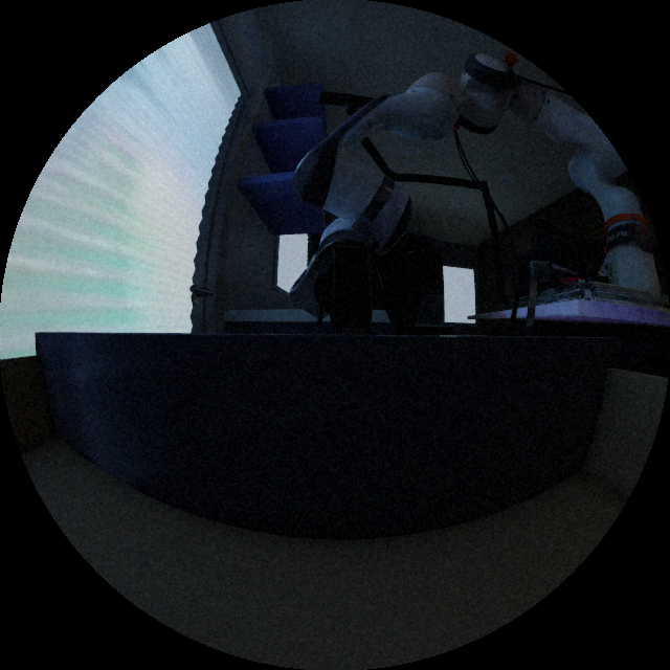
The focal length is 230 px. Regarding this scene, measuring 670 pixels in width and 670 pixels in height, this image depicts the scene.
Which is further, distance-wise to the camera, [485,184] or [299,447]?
[485,184]

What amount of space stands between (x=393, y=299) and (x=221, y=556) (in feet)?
1.032

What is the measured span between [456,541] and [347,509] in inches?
3.18

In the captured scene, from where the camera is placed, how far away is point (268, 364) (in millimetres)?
106

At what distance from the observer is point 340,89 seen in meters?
0.957

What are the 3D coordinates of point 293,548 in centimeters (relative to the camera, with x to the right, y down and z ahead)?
(-2.6, 13.3, 10.0)

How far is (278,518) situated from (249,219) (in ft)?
3.473

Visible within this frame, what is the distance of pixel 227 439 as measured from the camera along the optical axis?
0.108 m

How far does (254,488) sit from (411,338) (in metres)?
0.121

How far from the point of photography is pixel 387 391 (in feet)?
0.346

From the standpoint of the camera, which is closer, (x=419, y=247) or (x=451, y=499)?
(x=451, y=499)

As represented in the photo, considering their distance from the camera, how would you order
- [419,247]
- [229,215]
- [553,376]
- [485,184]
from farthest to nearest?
[229,215] > [485,184] > [419,247] > [553,376]

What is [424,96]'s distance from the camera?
0.697ft

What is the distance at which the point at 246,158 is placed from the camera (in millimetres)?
739

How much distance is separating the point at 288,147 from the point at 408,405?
4.130ft

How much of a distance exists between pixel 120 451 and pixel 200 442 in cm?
9.8

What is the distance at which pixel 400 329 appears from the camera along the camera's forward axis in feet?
1.043

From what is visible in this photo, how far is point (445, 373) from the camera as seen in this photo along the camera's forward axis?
0.105m

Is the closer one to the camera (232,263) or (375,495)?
(375,495)

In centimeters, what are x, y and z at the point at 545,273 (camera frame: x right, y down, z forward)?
(31.7, -9.2, 23.7)

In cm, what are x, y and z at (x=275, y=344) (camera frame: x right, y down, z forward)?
(-2.8, 0.5, 10.6)

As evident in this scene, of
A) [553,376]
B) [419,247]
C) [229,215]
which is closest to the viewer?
[553,376]

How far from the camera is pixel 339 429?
10.7 centimetres
